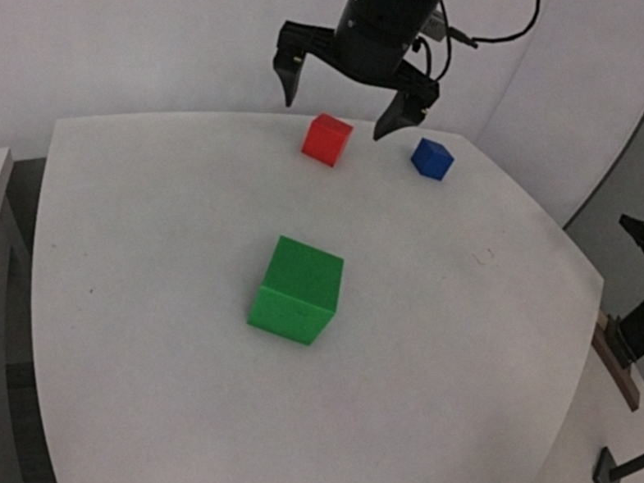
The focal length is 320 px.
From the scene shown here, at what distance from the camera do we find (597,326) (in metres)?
0.47

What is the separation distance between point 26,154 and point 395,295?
0.51m

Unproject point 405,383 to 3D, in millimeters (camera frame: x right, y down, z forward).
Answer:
(69, 114, 232)

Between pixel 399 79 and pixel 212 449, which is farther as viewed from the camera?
pixel 399 79

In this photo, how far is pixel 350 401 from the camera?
0.21 meters

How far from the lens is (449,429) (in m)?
0.21

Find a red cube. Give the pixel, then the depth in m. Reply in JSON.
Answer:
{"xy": [334, 140], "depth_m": 0.399}

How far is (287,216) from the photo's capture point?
31.9 cm

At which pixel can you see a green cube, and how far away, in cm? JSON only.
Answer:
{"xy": [306, 274], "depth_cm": 20.8}

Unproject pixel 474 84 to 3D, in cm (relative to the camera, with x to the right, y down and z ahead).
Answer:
(43.1, -41.5, 72.3)

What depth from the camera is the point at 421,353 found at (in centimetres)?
25.9

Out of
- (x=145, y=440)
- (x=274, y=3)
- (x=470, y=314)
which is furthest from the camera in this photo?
(x=274, y=3)

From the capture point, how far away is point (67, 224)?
207mm

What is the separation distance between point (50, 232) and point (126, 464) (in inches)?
7.64

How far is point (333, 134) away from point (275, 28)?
182 mm

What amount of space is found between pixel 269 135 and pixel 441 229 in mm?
277

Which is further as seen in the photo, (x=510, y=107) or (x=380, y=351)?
(x=510, y=107)

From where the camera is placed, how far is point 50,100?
264 mm

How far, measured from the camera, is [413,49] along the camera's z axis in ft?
0.67

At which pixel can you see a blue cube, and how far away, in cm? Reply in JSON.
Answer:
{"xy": [431, 161], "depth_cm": 50.1}
